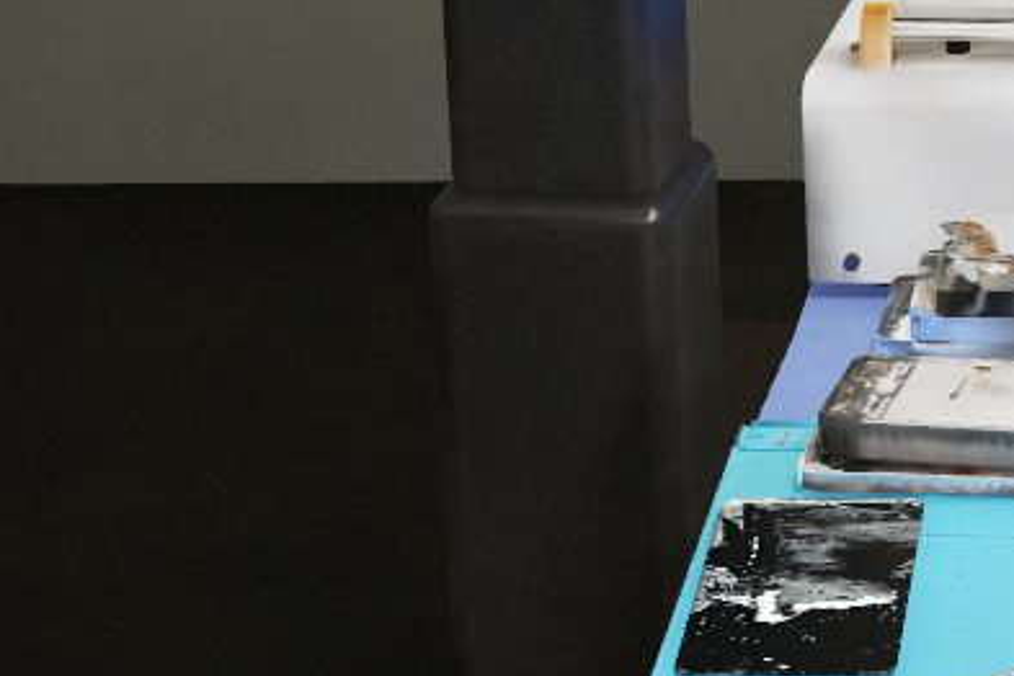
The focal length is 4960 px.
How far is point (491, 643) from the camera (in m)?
2.417
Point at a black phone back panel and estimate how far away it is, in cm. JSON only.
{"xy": [762, 553], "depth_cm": 172.8}
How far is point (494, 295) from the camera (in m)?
2.360
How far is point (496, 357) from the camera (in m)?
2.370
